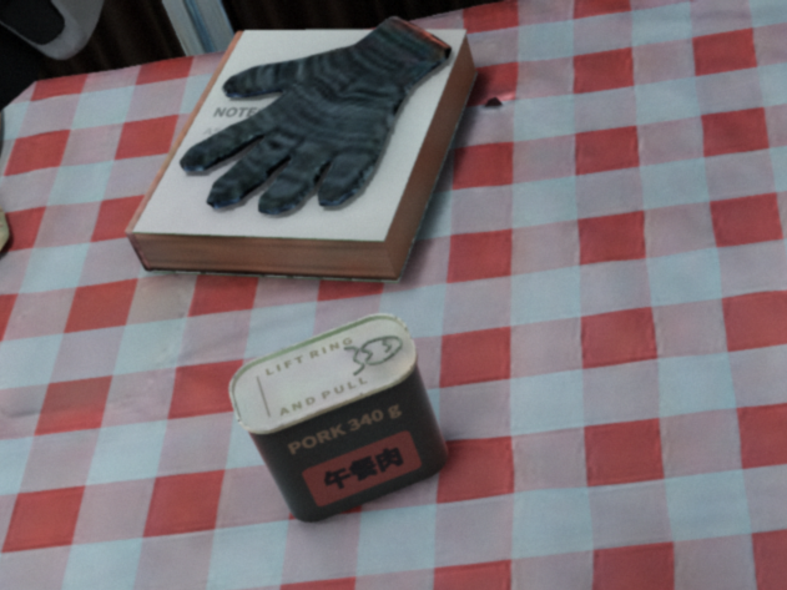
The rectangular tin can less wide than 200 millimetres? Yes.
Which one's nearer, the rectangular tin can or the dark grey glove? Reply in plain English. The rectangular tin can, it seems.
